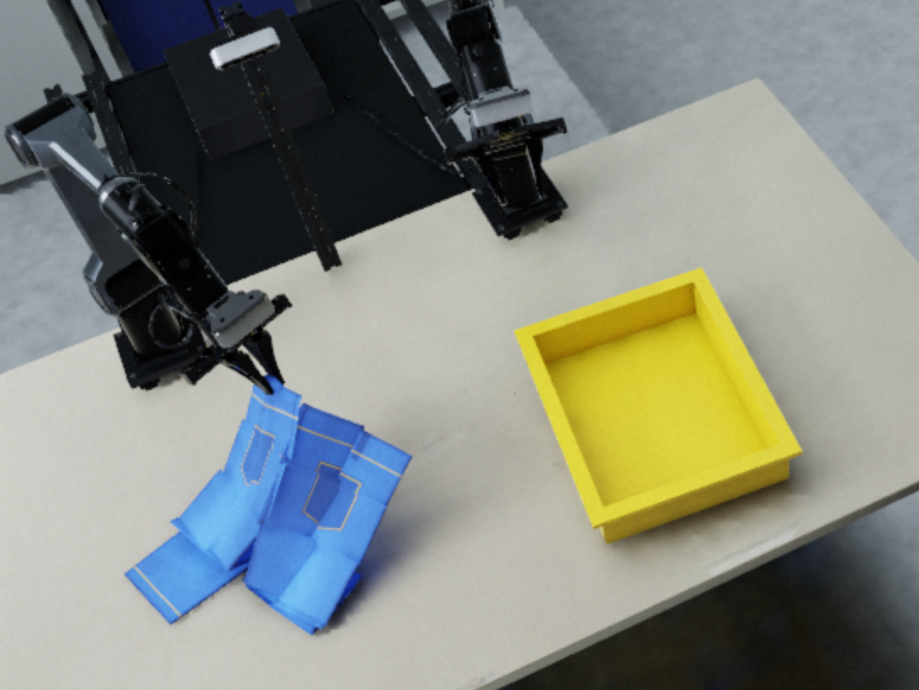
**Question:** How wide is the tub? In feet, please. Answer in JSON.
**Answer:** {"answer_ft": 1.0}

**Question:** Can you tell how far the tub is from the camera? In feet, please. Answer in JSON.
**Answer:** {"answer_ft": 6.6}

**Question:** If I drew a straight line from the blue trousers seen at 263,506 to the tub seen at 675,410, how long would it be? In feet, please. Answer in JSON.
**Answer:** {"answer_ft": 1.9}

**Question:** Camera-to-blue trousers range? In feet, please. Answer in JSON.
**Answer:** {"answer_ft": 6.0}

